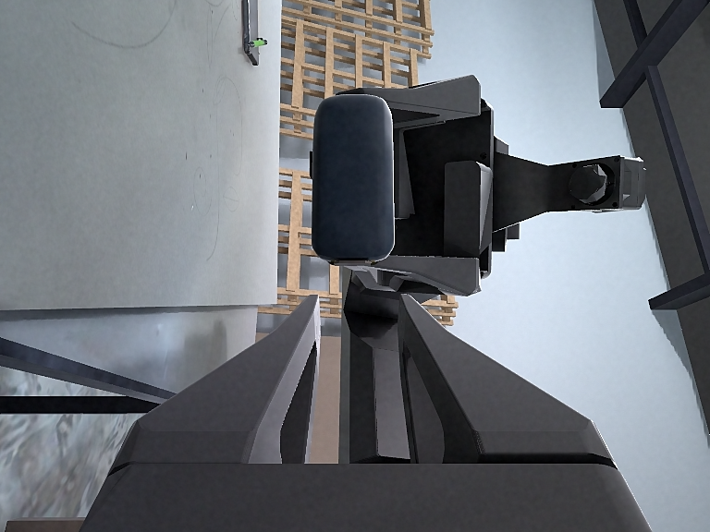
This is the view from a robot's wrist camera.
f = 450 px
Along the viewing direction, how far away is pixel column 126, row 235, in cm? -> Roughly 35.9 cm.
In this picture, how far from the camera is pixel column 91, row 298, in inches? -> Close to 12.2 in.
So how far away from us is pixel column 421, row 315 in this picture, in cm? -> That's 11.5 cm.
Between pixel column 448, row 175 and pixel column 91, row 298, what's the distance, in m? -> Roughly 0.254 m.
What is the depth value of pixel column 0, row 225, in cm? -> 23.1 cm.
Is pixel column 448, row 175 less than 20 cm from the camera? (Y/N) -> N
